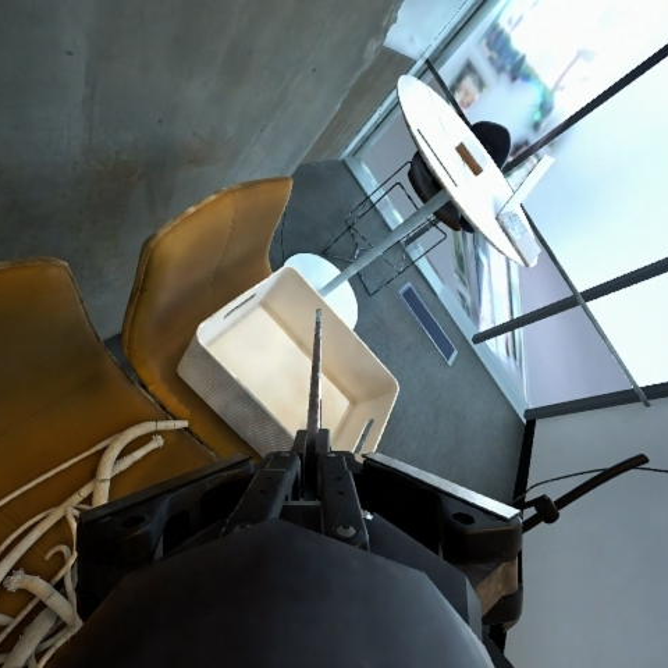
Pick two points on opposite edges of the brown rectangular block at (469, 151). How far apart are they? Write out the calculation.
Physical span ~ 14.0 cm
Endpoints: (461, 140), (484, 171)
Apparent span = sqrt((484 - 461)**2 + (171 - 140)**2) = 39 px
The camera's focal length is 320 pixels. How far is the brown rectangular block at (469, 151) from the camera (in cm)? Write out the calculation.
Distance from the camera = focal length * physical span / apparent span = 320 * 14.0 / 39 = 114.9 cm
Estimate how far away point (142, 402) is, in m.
0.538
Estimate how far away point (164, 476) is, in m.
0.525
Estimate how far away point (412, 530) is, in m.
0.111
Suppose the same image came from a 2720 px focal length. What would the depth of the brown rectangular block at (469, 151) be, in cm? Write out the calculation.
Distance from the camera = focal length * physical span / apparent span = 2720 * 14.0 / 39 = 976.4 cm
